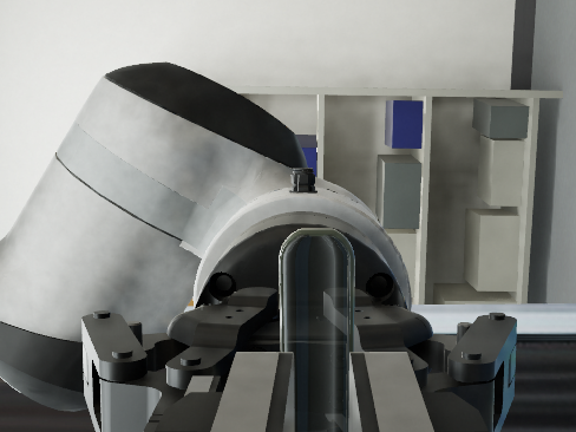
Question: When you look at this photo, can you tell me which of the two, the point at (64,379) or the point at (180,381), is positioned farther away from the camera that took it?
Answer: The point at (64,379).

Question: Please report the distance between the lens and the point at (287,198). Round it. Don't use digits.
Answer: Thirty-three centimetres.

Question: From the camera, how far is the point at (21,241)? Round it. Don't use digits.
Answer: Forty centimetres.

